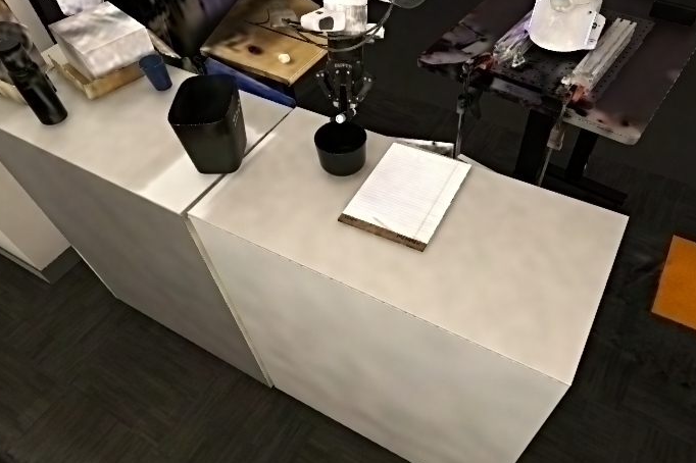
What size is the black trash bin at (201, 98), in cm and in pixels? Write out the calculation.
Actual size ≈ 24.3 cm
Edges: (198, 75), (214, 174)
Size in pixels = √((214 - 198)² + (174 - 75)²) = 100 px
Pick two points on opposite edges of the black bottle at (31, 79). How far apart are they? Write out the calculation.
Actual size ≈ 7.5 cm
Edges: (18, 89), (42, 73)
Size in pixels = √((42 - 18)² + (89 - 73)²) = 29 px
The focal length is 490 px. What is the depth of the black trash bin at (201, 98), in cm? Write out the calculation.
Depth = focal length · actual size / size in pixels = 490 · 24.3 / 100 = 119.1 cm
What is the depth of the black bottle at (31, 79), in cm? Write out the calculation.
Depth = focal length · actual size / size in pixels = 490 · 7.5 / 29 = 126.7 cm
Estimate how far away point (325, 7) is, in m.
0.972
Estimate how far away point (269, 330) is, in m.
1.518
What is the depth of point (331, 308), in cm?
116.5
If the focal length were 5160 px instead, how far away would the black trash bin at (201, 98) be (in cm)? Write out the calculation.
Depth = focal length · actual size / size in pixels = 5160 · 24.3 / 100 = 1253.9 cm
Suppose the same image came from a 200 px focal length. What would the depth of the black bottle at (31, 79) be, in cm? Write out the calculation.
Depth = focal length · actual size / size in pixels = 200 · 7.5 / 29 = 51.7 cm
